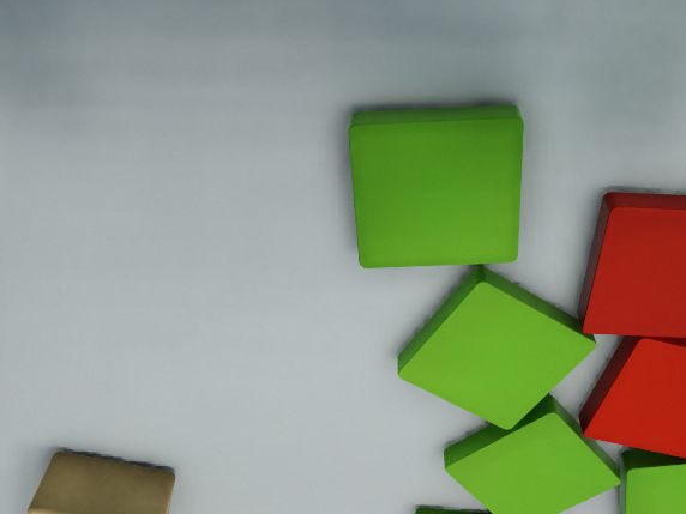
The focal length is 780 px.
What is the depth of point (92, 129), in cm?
11.9
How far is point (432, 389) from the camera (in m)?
0.140
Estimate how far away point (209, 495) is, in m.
0.164
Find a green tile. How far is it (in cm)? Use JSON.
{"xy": [434, 161], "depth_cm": 11.6}
